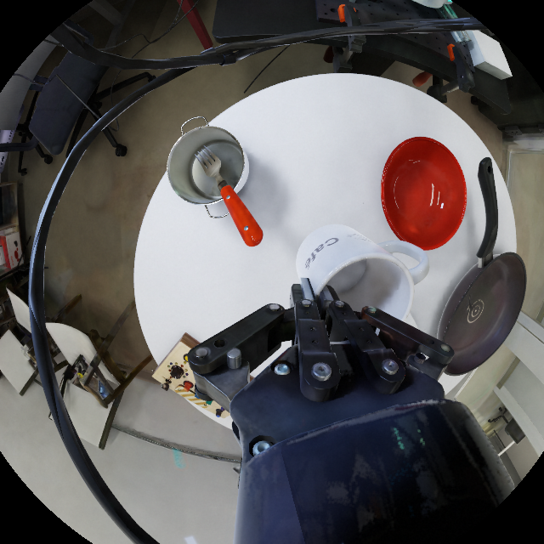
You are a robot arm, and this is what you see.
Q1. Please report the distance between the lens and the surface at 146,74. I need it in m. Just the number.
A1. 0.669

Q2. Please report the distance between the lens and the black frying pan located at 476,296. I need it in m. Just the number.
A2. 0.353

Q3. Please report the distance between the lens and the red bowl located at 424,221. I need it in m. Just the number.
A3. 0.295

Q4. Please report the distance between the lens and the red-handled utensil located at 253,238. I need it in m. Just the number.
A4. 0.189

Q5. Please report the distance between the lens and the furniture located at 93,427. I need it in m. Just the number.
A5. 0.730

